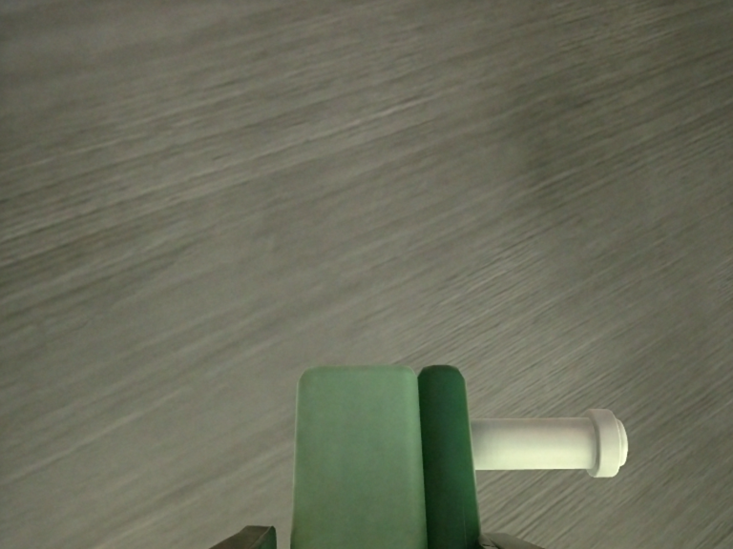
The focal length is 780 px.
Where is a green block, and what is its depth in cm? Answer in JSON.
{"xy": [397, 425], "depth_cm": 12.5}
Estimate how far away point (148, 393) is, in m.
0.256
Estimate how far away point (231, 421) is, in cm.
27.5
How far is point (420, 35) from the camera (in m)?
0.298
